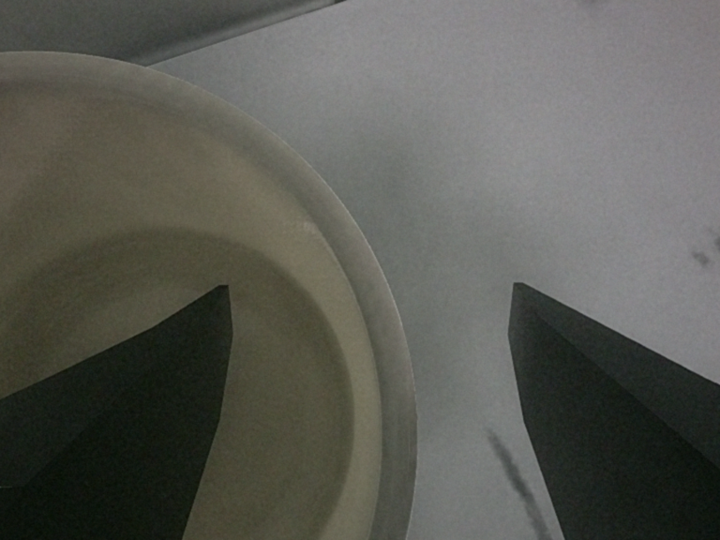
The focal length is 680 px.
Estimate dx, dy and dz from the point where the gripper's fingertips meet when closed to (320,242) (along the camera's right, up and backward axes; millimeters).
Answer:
(-7, 11, 22)

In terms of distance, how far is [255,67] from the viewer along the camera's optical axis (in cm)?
18.2

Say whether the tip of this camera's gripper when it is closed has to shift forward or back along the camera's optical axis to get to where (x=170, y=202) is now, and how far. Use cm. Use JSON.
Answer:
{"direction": "forward", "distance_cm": 2.2}

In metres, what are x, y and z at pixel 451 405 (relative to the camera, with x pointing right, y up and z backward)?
(0.022, -0.033, -0.163)

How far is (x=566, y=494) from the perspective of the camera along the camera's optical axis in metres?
0.087

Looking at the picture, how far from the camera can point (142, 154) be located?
0.107m

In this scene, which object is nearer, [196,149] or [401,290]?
[196,149]

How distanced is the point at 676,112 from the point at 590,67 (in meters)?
0.026

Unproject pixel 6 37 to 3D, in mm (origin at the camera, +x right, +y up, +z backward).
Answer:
(-81, 53, -155)

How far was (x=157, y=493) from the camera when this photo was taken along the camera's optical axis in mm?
79

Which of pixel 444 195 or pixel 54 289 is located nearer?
pixel 54 289

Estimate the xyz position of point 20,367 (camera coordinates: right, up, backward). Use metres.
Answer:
(-0.077, -0.022, -0.154)

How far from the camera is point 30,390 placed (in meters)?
0.069

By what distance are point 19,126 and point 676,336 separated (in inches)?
5.95

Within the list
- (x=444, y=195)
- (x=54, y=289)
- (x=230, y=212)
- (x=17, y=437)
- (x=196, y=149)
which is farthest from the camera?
(x=444, y=195)

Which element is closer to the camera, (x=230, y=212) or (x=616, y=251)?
(x=230, y=212)

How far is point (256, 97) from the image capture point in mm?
180

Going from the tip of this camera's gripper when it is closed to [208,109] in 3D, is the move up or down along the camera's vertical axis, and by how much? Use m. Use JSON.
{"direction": "up", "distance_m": 0.028}

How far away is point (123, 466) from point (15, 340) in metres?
0.099

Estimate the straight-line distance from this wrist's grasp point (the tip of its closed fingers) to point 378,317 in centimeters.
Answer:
3.0

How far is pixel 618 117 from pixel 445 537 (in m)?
0.117

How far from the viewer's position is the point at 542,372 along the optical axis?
92mm

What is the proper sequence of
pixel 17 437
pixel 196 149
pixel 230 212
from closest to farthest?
pixel 17 437
pixel 196 149
pixel 230 212

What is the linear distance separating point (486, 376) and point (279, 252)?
6.3 centimetres

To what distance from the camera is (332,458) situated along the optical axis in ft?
0.497

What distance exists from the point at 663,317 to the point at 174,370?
132 mm

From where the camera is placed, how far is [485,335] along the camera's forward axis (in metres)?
0.167
